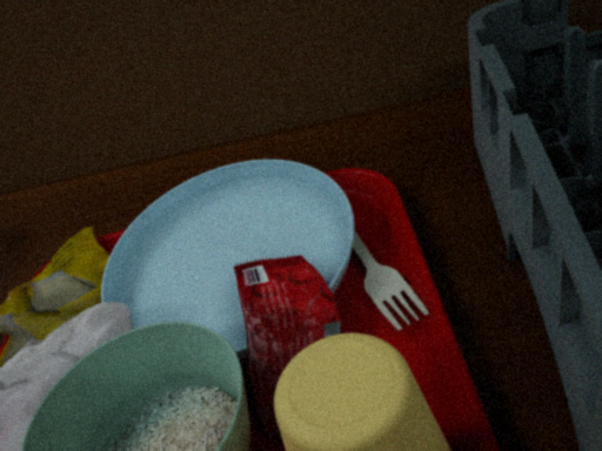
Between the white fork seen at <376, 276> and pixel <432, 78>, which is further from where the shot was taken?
pixel <432, 78>

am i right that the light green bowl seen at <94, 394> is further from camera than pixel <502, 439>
yes

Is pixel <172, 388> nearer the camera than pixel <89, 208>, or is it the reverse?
pixel <172, 388>

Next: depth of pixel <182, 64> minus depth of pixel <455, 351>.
approximately 24.9 cm

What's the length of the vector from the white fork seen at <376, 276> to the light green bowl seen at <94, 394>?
approximately 18.7 cm

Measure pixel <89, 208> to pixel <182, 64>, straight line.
approximately 16.6 cm

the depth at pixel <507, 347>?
approximately 34.4 cm

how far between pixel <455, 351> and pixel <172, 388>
approximately 17.0 cm

